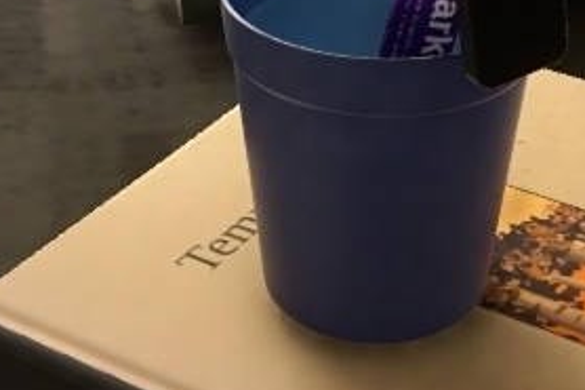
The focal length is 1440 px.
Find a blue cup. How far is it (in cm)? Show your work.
Pixel: (402, 140)
Edges: (246, 152), (521, 108)
Apparent span = sqrt((521 - 246)^2 + (152 - 108)^2) = 278 px
True span ≈ 6.4 cm
Distance from the camera = focal length * true span / apparent span = 1440 * 6.4 / 278 = 33.2 cm
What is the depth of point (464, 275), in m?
0.341
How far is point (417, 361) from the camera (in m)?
0.340
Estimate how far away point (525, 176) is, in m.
0.412
